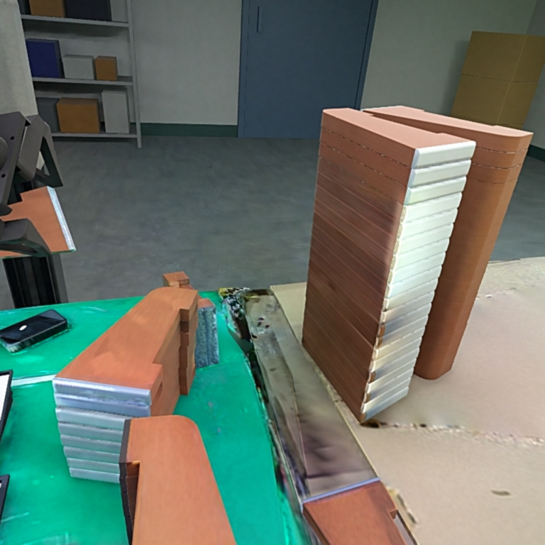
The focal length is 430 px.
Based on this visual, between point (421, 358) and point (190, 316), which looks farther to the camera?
point (421, 358)

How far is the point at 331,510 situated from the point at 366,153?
31.8 cm

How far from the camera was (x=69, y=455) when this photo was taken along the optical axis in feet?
1.257

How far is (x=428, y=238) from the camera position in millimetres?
391

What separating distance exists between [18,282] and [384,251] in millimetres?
902

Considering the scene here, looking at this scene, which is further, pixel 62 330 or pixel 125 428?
pixel 62 330

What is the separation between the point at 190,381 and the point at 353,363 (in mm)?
190

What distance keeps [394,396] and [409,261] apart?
0.194 meters

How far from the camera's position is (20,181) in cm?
39.3

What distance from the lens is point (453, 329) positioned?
0.516 metres

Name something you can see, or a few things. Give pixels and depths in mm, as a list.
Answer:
- brown block [438,151]: 340 mm
- wooden block [112,372]: 357 mm

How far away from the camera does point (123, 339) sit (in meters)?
0.393

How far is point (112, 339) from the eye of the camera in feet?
1.286

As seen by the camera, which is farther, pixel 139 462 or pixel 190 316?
pixel 190 316

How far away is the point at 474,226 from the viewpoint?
45.0 centimetres

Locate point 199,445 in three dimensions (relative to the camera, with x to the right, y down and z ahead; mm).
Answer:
(-51, 121, 302)

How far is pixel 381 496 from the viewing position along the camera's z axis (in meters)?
0.393

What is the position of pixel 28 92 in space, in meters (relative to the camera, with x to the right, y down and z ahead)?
(-0.410, -0.302, 0.724)
